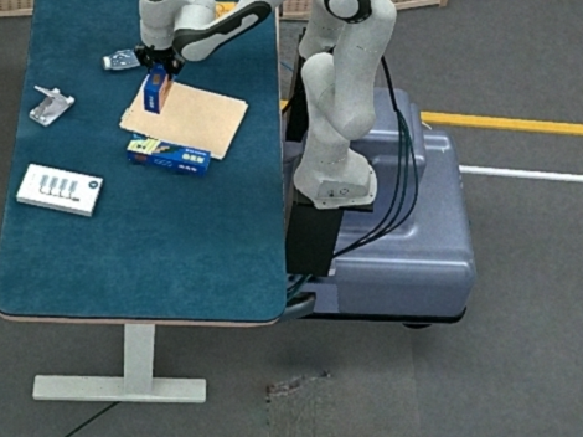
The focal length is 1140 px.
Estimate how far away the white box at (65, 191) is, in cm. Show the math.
True span ≈ 20.2 cm
Edge pixels: (19, 181), (97, 198)
Span in pixels = √((97 - 19)² + (198 - 181)²) = 80 px
Distance = focal length · true span / span in pixels = 1140 · 20.2 / 80 = 287.9 cm
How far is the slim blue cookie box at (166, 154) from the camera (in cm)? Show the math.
True span ≈ 21.3 cm
Edge pixels: (129, 146), (208, 164)
Span in pixels = √((208 - 129)² + (164 - 146)²) = 81 px
Distance = focal length · true span / span in pixels = 1140 · 21.3 / 81 = 299.8 cm
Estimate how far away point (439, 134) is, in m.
3.711
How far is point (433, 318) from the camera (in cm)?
351.3
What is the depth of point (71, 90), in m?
3.154
